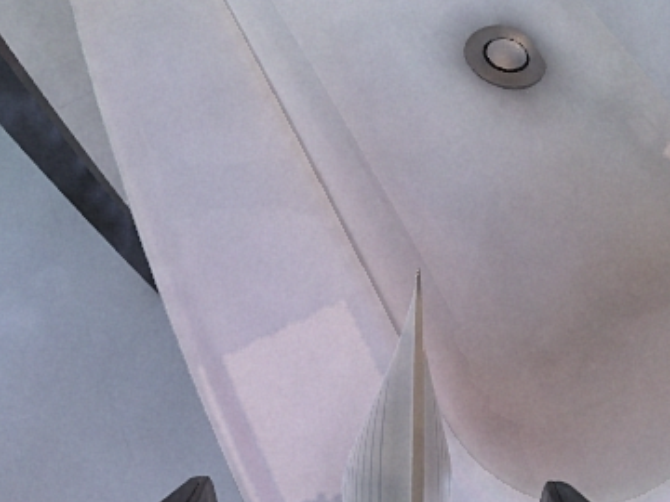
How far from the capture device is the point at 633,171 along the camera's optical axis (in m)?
0.368

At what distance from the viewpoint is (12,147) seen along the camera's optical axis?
45.05 inches

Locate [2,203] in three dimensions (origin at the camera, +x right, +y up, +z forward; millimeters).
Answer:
(-650, 108, 1093)

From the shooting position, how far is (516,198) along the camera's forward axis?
366 millimetres

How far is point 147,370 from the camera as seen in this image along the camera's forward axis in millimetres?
941

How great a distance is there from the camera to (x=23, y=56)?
0.687m

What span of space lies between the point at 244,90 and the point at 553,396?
0.669 feet

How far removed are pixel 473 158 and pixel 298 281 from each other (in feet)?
0.659

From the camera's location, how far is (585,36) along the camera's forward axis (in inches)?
15.93

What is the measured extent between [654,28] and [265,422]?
1.188ft

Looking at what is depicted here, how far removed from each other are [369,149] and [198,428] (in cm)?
67.2

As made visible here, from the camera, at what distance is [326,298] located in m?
0.213

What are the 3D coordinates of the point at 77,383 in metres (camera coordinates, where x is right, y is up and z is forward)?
(-0.428, -0.208, 0.940)

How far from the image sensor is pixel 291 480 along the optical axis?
18.9 centimetres

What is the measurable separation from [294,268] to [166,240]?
50 millimetres

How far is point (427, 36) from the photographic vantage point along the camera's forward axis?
1.391 feet

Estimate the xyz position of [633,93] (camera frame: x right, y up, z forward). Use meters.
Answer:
(0.202, 0.113, 0.382)

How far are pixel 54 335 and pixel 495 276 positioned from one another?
0.866m
